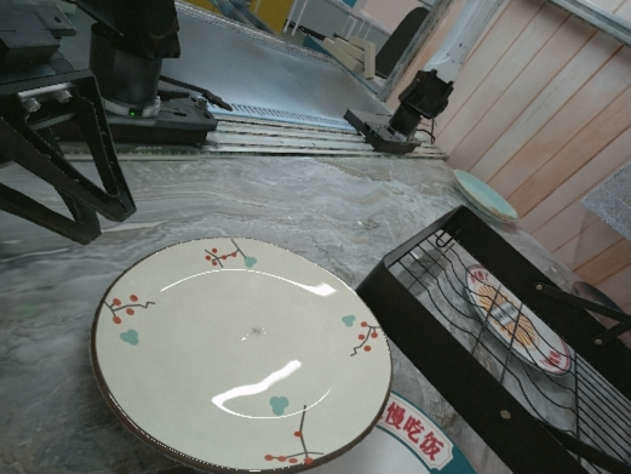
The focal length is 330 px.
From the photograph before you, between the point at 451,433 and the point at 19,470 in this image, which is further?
the point at 451,433

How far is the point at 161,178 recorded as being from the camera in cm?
33.8

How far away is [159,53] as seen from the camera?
12.02 inches

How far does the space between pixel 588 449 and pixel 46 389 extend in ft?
1.135

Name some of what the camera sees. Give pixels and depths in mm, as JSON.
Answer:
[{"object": "pale green plate", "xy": [485, 196], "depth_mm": 869}, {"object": "cream plate", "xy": [239, 404], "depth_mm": 185}]

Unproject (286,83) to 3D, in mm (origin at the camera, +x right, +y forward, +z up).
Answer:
(-66, 763, 349)

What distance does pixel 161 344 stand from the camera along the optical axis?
201 millimetres

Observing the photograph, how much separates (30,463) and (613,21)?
3.716 ft

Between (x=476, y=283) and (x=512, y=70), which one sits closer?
(x=476, y=283)

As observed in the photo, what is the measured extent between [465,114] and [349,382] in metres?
0.993

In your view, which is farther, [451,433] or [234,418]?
[451,433]

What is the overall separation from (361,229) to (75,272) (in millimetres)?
326

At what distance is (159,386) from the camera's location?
177 mm

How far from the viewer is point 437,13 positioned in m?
0.963

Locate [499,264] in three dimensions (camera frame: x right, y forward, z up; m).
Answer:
(0.273, 0.486, -0.042)

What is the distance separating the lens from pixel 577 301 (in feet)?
1.418

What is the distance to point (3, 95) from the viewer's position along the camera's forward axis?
5.61 inches

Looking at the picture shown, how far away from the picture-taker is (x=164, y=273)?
246 mm
